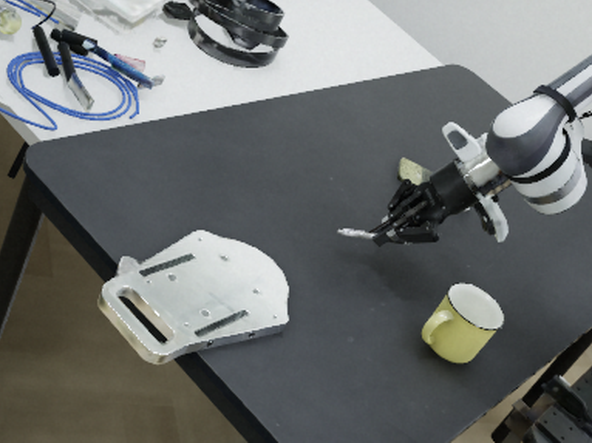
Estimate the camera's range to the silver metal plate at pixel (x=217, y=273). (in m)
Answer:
1.29
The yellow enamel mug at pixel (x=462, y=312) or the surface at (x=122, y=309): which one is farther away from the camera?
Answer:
yellow enamel mug at pixel (x=462, y=312)
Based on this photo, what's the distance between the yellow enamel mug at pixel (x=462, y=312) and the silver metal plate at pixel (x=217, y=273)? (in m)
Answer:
0.40
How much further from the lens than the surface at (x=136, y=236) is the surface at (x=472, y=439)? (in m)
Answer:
1.11
